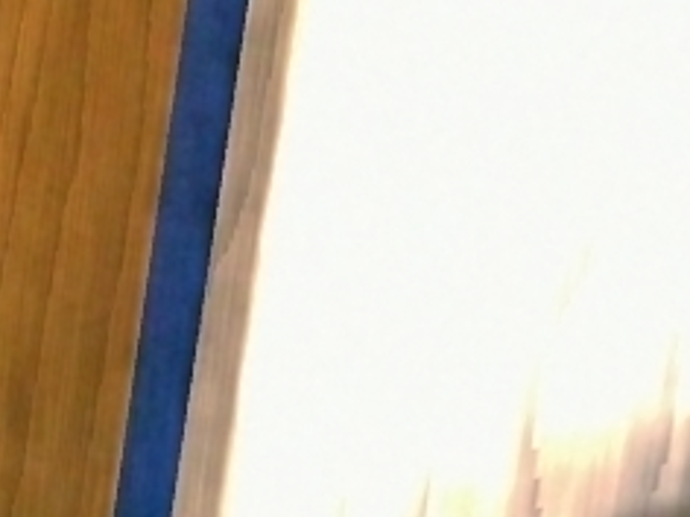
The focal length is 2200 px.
Input: Estimate the distance from the camera to the surface at (x=118, y=185). [millimetres] Digits only.
Output: 121
Input: Give the depth of the surface at (x=644, y=430) relative to the camera. [millimetres] Digits only.
Output: 122
Input: Quick check: how far is the surface at (x=118, y=185) from the surface at (x=138, y=357) (millimetres)? Digits only.
Output: 10
Input: how far between the surface at (x=355, y=188) and the surface at (x=644, y=430)
[millimetres] Digits only.
Output: 24
Input: How far is the surface at (x=138, y=357) from me, looking through this camera (millimetres)? Digits only.
Output: 117
